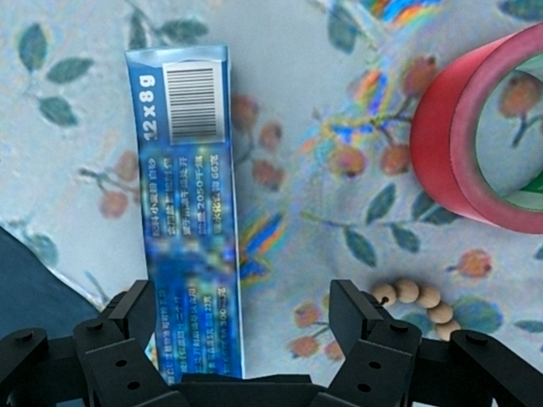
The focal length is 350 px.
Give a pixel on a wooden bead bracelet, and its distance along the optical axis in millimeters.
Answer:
(381, 291), 235 millimeters

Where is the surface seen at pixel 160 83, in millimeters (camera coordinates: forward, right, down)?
(165, -53, -56)

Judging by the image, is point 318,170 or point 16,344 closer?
point 16,344

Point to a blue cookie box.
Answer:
(174, 115)

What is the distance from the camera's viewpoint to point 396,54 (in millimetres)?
220

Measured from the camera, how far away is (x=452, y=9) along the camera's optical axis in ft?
0.722

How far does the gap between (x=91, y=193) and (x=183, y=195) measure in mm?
85

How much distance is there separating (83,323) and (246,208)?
14.0 centimetres

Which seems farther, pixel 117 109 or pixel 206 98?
pixel 117 109

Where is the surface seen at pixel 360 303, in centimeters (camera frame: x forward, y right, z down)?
(12.4, 2.9, 3.5)

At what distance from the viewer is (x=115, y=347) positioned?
79 millimetres

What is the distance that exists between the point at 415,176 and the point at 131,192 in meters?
0.180

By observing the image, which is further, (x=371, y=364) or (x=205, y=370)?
(x=205, y=370)

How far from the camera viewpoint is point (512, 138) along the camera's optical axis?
24.1 centimetres

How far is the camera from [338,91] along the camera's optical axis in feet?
0.730

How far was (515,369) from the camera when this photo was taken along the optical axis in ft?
0.295

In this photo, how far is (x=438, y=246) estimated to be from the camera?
247 millimetres

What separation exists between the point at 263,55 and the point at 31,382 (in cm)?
19.8

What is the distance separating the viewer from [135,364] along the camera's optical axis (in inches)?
2.88
